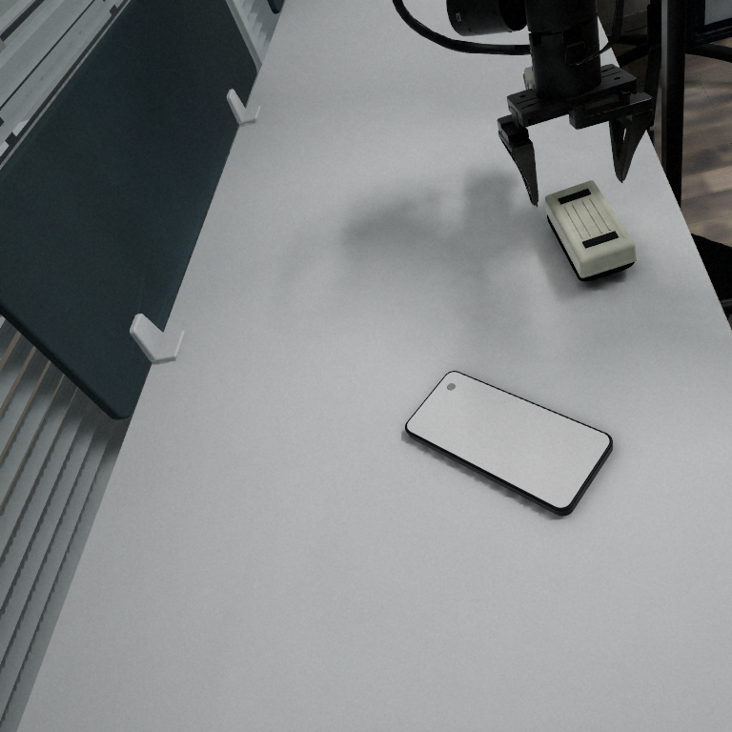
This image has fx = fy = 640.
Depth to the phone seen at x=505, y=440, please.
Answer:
20.4 in
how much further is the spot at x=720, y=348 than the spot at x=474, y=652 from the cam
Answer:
3.4 in
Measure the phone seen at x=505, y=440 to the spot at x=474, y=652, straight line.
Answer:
6.4 in
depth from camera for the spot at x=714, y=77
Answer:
79.6 in
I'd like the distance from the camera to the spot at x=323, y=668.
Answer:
18.1 in
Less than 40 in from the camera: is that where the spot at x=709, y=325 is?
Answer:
yes
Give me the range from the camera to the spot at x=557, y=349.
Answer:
22.6 in
